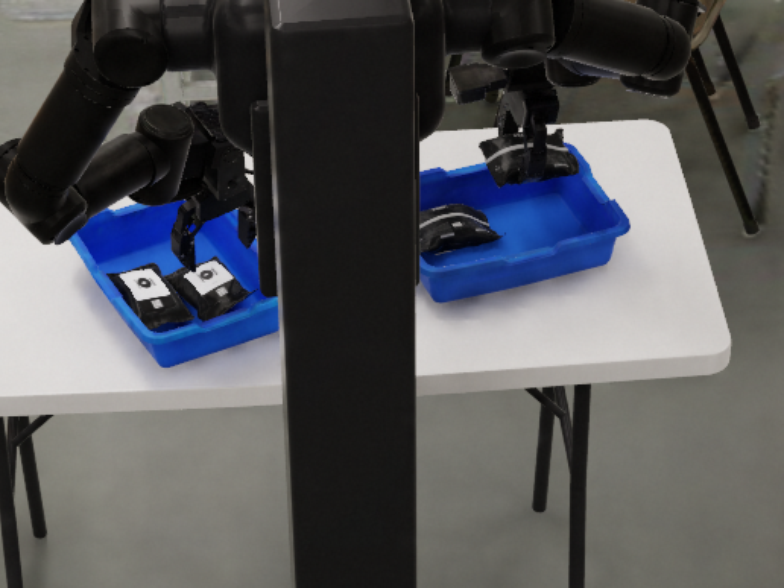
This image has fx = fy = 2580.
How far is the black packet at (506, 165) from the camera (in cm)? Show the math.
True span ~ 7.5 cm
Endpoints: (499, 136), (511, 185)
Span in pixels = sqrt((511 - 499)**2 + (185 - 136)**2) = 50 px
Depth = focal length * true span / span in pixels = 2580 * 7.5 / 50 = 387.0 cm
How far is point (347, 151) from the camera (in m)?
2.735
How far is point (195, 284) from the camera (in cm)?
366.5
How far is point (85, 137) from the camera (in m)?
3.026
